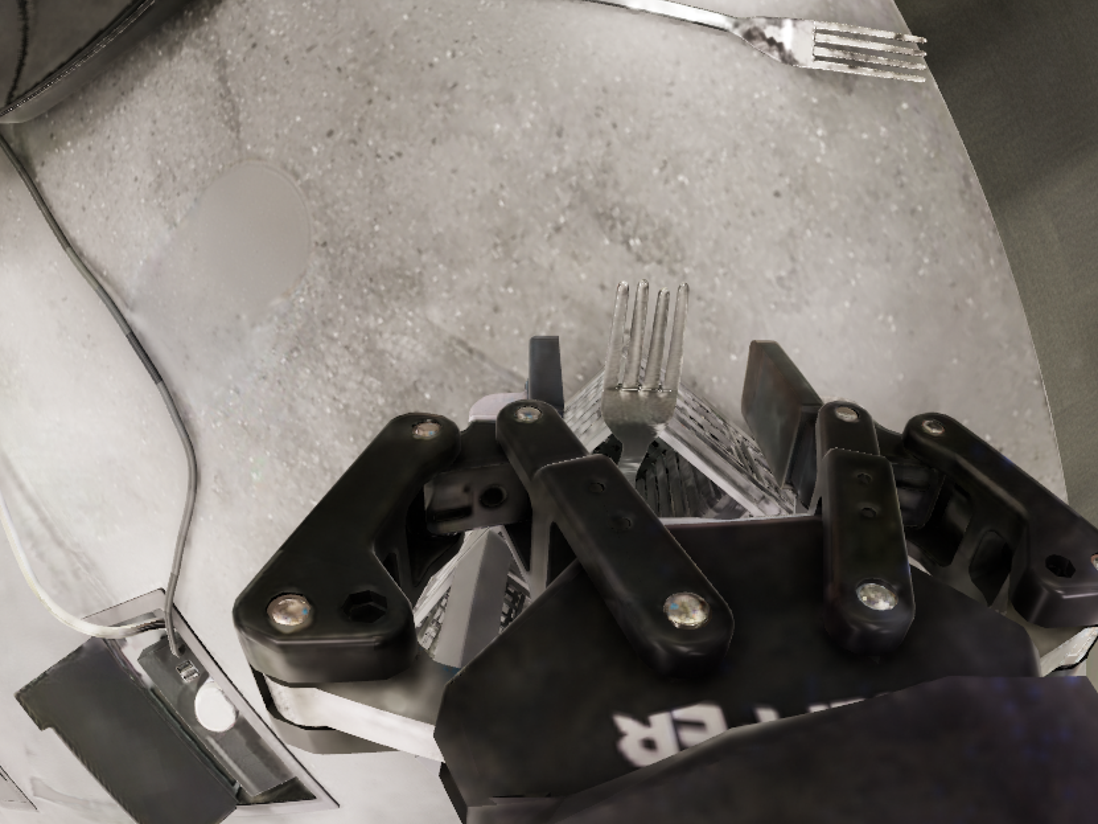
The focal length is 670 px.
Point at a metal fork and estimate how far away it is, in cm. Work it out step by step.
Pixel: (644, 419)
Edges: (603, 376), (678, 387)
Size in the image = √((678 - 603)² + (387 - 376)²) = 76 px
Actual size ≈ 2.0 cm
Depth = focal length · actual size / size in the image = 670 · 2.0 / 76 = 17.6 cm
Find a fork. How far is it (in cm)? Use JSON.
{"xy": [792, 36], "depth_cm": 27.6}
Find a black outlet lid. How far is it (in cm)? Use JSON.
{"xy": [60, 696], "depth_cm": 39.0}
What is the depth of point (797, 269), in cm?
30.0
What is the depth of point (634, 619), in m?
0.073
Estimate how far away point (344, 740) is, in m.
0.080
